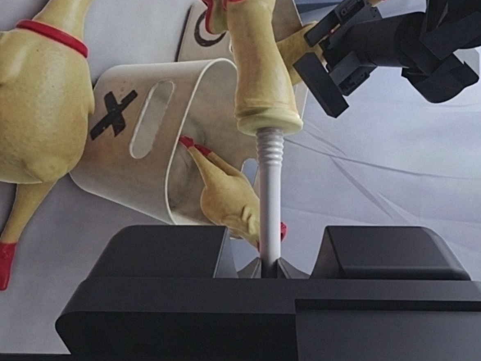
[INFO] fingers to the yellow rubber chicken near (35, 143) forward along the gripper's pointing direction: 8 centimetres
[INFO] Hand cam up/down from the tool axis for the yellow rubber chicken near (35, 143): up
[INFO] the yellow rubber chicken near (35, 143) sideways correction: 17 centimetres to the left
